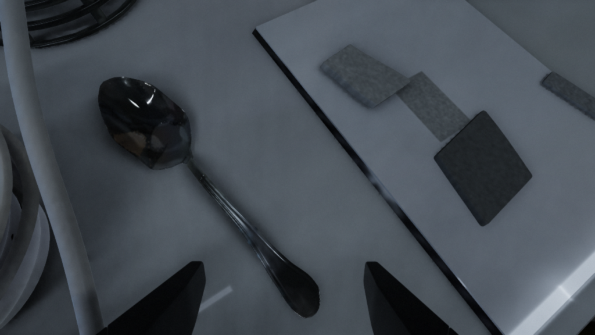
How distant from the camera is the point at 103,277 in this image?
0.580 ft

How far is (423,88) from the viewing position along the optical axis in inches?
9.34

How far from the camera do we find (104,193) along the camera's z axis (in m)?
0.197

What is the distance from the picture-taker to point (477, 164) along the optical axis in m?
0.209

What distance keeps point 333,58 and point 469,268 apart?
0.611ft

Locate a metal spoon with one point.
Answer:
(154,141)

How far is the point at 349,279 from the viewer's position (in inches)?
7.18

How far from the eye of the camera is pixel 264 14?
26.9 centimetres

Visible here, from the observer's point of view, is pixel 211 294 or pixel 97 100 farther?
pixel 97 100

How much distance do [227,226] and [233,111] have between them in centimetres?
9.3

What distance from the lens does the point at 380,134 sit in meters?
0.218

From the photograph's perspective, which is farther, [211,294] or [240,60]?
[240,60]

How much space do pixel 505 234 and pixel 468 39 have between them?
17.9cm

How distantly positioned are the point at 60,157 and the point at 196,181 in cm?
10.3

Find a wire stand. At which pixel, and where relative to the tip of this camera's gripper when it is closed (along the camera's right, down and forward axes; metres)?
(87, 5), offset (-0.172, -0.175, 0.131)

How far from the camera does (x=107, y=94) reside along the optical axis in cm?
20.2

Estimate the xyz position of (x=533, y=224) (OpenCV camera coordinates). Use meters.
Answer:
(0.164, 0.040, 0.196)

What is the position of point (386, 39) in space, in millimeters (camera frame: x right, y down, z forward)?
(81, -117, 257)

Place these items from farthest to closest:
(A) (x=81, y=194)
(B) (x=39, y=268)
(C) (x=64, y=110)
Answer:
(C) (x=64, y=110) → (A) (x=81, y=194) → (B) (x=39, y=268)

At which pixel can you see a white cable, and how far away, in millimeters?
(46, 182), 108 millimeters
